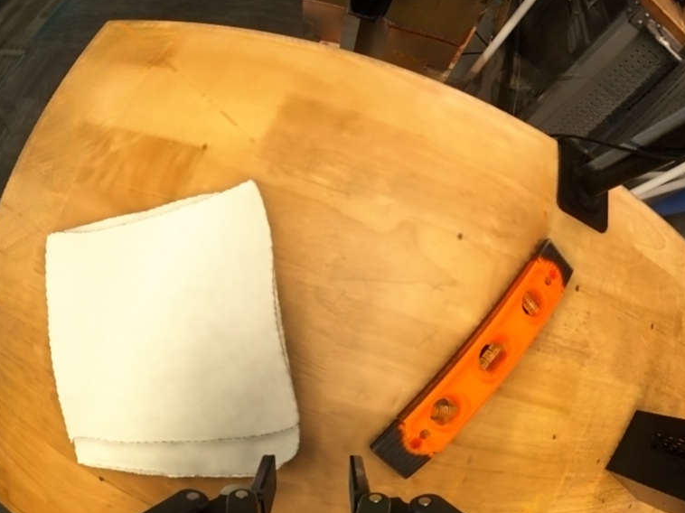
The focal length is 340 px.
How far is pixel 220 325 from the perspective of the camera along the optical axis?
217 mm

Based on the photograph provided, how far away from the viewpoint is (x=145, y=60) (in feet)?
0.876

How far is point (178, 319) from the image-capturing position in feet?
0.705

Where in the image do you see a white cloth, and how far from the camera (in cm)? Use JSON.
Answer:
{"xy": [194, 375], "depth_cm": 20.9}

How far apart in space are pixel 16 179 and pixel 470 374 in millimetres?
471

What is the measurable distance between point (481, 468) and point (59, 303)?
14.92 inches

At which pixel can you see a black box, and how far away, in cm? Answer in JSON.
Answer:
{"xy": [638, 462], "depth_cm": 20.3}

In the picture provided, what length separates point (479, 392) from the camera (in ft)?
0.736

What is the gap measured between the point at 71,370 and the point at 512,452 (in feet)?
1.239

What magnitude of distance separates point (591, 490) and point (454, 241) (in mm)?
327

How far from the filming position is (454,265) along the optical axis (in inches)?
10.18

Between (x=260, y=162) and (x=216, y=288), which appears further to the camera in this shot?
(x=260, y=162)

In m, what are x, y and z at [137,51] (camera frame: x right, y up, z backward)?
(-0.217, 0.225, -0.269)

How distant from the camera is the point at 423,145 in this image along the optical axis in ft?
0.904

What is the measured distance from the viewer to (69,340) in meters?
0.198

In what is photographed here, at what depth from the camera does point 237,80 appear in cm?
27.0

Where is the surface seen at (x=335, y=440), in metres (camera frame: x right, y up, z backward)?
(-0.004, -0.137, -0.224)

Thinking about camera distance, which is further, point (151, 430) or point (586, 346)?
point (586, 346)
